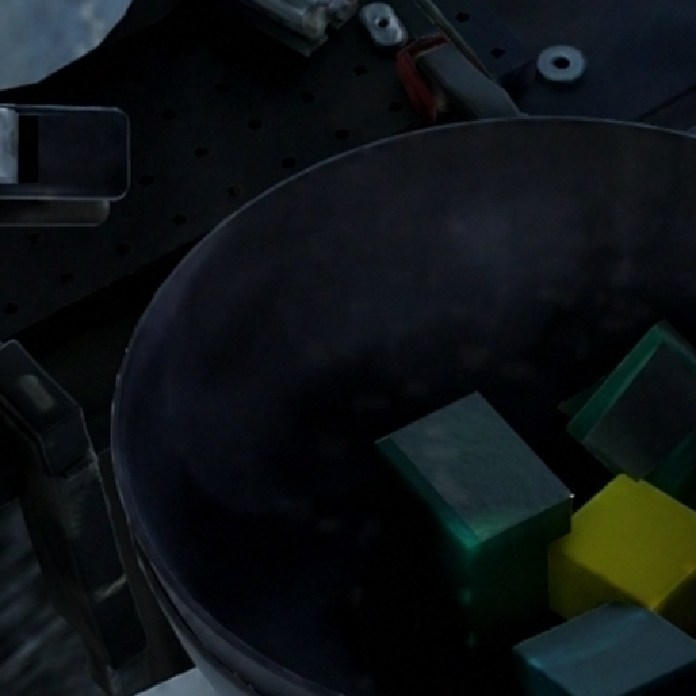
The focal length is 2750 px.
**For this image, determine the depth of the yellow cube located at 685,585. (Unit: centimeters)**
Maybe 56.4 centimetres.

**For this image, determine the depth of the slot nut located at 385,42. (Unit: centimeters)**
Maybe 113.0 centimetres.

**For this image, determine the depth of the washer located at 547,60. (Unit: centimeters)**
Maybe 113.8 centimetres.

